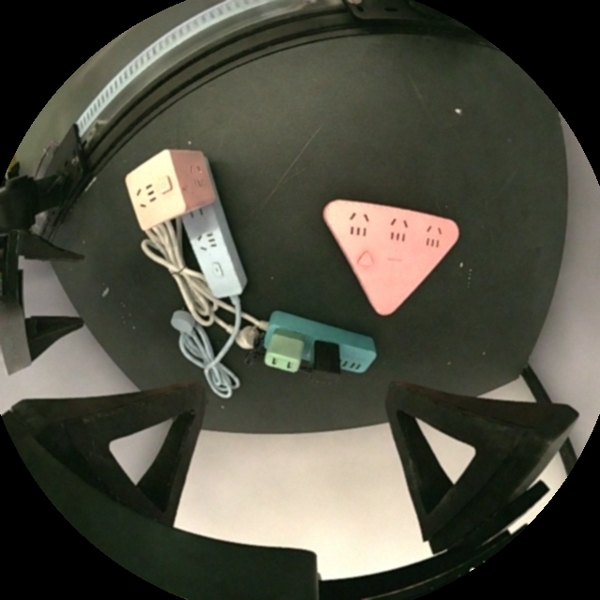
<question>i need the depth for the green plug at (288, 358)
(A) 11.3 centimetres (B) 53.9 centimetres (C) 5.2 centimetres (D) 24.6 centimetres</question>
<answer>D</answer>
<question>Which is closer to the camera if you compare the light blue power strip at (232, 275) and the pink triangular socket at (384, 234)?
(A) the light blue power strip (B) the pink triangular socket</question>
<answer>B</answer>
<question>From this vantage point, how far off is the black plug at (329, 362)?
(A) 39.4 centimetres (B) 26.0 centimetres</question>
<answer>B</answer>
